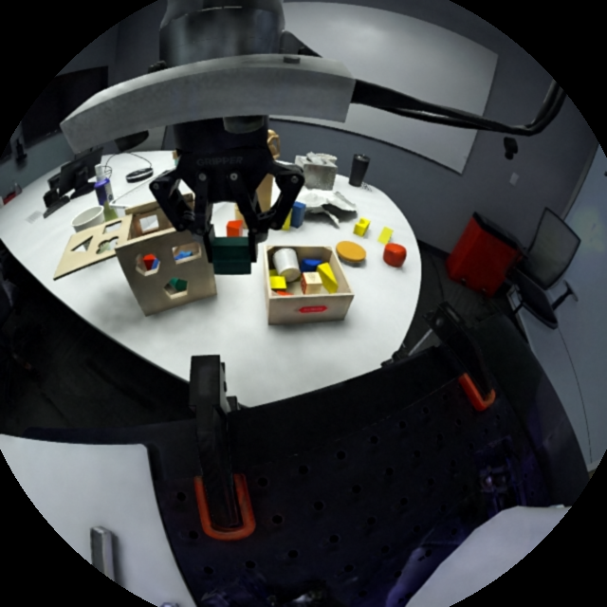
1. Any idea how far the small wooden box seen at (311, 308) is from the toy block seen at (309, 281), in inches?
2.5in.
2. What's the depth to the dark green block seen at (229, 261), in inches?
8.8in.
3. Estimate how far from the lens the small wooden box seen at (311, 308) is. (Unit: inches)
13.9in.
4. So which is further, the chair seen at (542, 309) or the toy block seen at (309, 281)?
The chair.
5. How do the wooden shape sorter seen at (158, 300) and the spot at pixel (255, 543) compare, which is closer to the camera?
The spot at pixel (255, 543).
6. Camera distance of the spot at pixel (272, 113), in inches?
2.7in.
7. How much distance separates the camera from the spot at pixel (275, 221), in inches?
7.7in.
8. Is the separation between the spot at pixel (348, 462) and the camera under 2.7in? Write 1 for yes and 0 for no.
0
